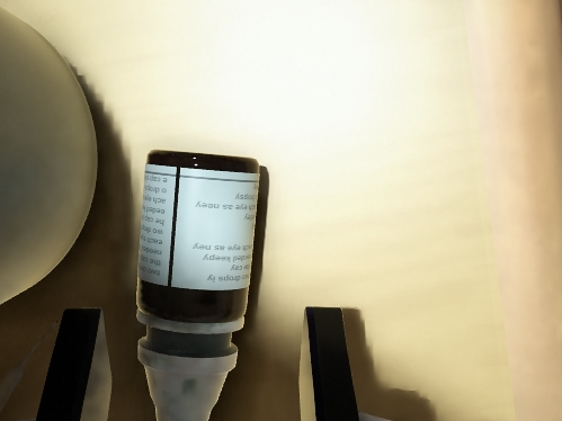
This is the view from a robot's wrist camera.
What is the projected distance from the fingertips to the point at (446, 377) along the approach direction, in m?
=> 0.019 m
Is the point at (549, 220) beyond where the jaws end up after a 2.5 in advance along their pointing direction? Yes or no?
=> no
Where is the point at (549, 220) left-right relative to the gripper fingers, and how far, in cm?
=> right 7.8 cm
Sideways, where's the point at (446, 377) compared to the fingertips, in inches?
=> right 2.2 in
